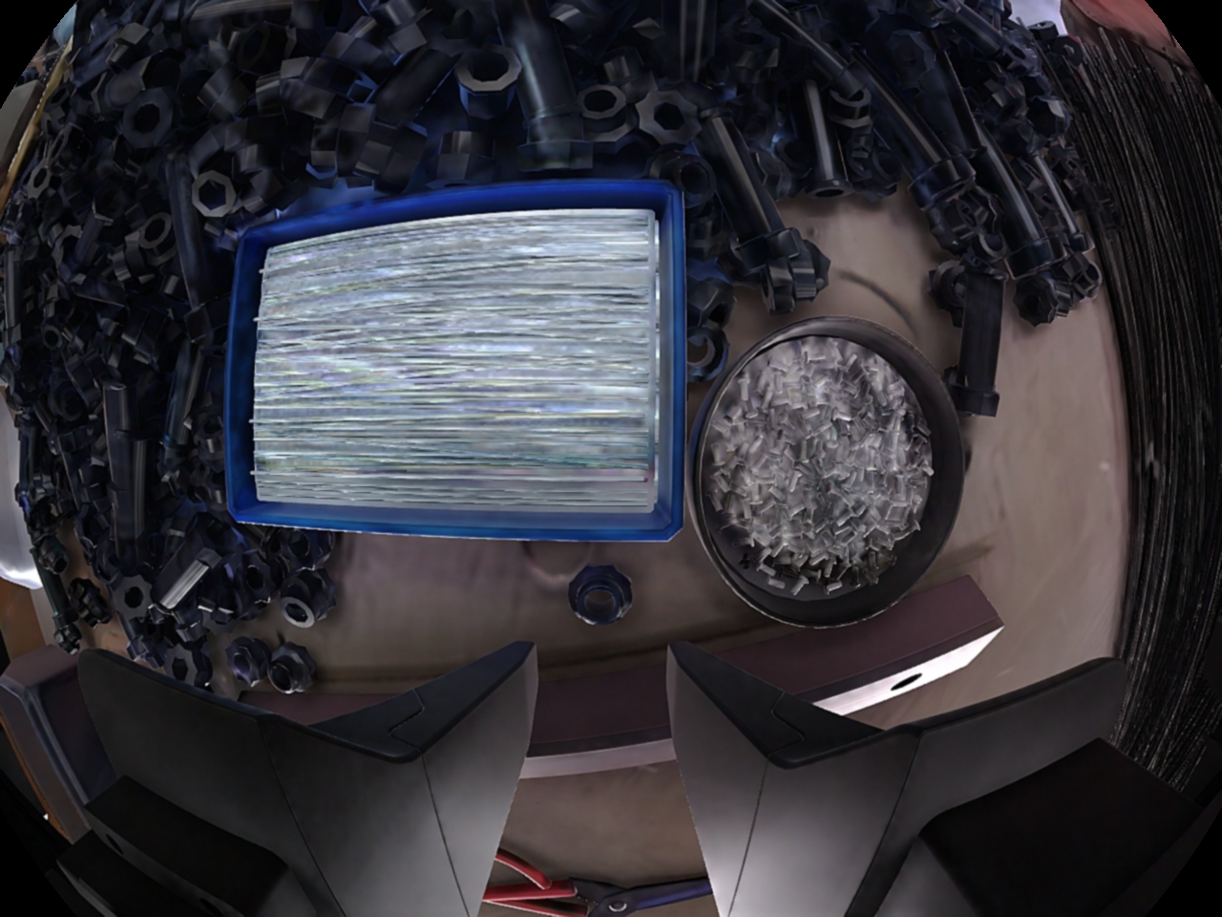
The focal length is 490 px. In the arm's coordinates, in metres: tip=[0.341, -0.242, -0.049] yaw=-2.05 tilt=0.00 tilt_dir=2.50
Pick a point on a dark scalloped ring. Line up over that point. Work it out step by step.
Dark scalloped ring: at (596, 575)
Going straight down, the gripper lands at: (604, 591)
Error right in the image ~ -0.003 m
Error up in the image ~ 0.008 m
Image right, in the arm's axes = (cos(yaw), sin(yaw)) = (cos(-2.05), sin(-2.05)) = (-0.461, -0.887)
Image up, in the arm's axes = (-sin(yaw), cos(yaw)) = (0.887, -0.461)
Move = error right * image right + error up * image up = -0.003 * (-0.461, -0.887) + 0.008 * (0.887, -0.461) = (0.008, -0.001) m
Target = tip + move = (0.341, -0.242) + (0.008, -0.001) = (0.349, -0.243) m
Distance to move = sqrt(0.008**2 + (-0.001)**2) = 0.008 m
Lined up before moving (within 0.02 m)? 0.008 < 0.02, so yes
